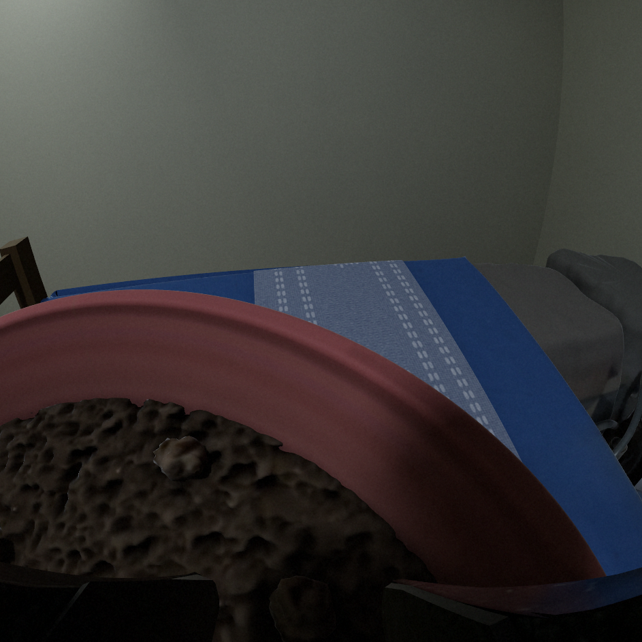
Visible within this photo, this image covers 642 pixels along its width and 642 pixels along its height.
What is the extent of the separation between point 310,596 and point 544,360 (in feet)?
0.964

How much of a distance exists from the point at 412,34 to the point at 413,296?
4.421ft

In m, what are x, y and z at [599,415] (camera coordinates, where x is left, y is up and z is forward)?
(-0.516, -0.171, 0.509)

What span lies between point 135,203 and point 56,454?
140.9 cm

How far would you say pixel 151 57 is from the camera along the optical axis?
97.2 cm

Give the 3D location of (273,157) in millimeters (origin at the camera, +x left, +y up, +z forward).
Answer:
(182, 632, 1282)

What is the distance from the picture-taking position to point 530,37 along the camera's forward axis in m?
1.084

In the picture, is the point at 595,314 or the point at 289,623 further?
the point at 595,314

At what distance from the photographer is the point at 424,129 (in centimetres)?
130.1

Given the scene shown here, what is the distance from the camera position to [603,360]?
0.485m

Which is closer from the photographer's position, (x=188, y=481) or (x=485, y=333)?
(x=188, y=481)

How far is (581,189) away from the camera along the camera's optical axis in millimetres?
1302

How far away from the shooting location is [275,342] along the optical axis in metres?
0.123

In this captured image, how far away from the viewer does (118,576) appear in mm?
90

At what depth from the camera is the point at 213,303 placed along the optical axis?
0.428ft

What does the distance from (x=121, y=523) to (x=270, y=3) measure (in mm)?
1498

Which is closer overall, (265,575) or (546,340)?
(265,575)
